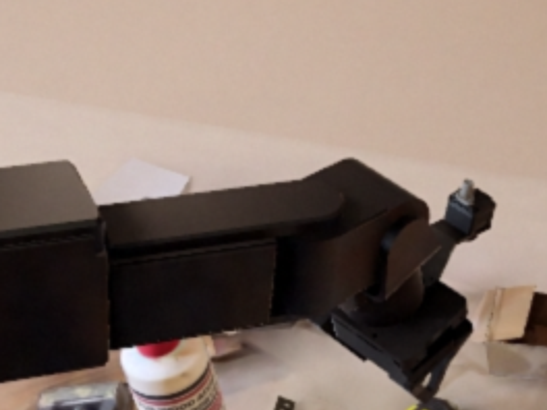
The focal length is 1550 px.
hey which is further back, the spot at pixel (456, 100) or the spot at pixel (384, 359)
The spot at pixel (456, 100).
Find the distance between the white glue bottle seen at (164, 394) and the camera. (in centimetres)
Approx. 109.1 cm.
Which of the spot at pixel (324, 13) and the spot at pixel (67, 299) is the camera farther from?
The spot at pixel (324, 13).
